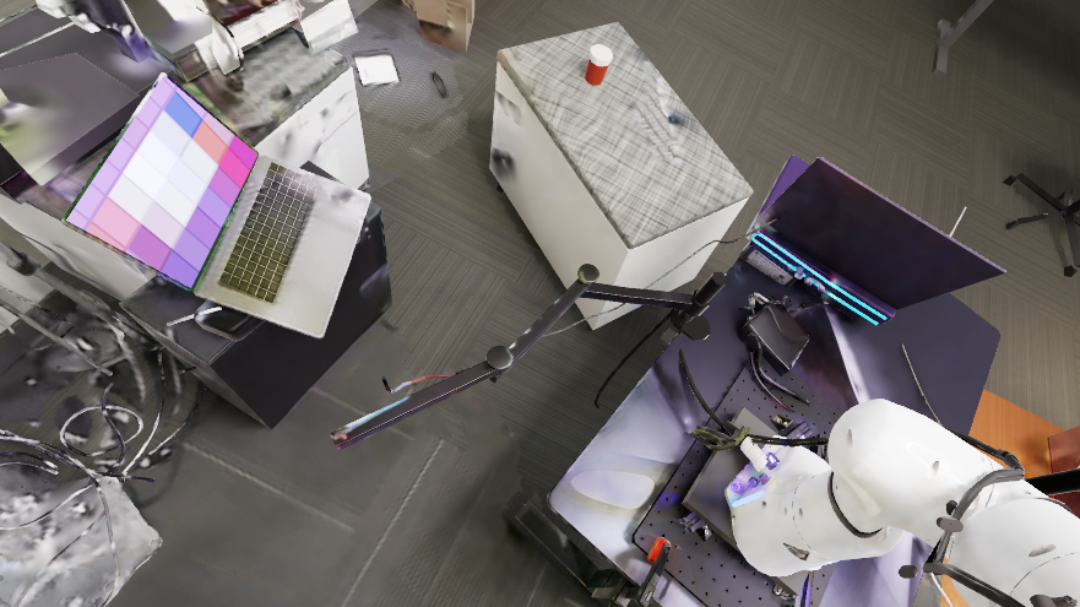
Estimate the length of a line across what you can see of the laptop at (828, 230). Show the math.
True size ≈ 38.4 cm
Opposite edges: (768, 193), (937, 296)
Size in pixels = √((937 − 768)² + (296 − 193)²) = 198 px
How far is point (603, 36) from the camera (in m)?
1.74
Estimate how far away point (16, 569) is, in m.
1.21
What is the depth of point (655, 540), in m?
0.82
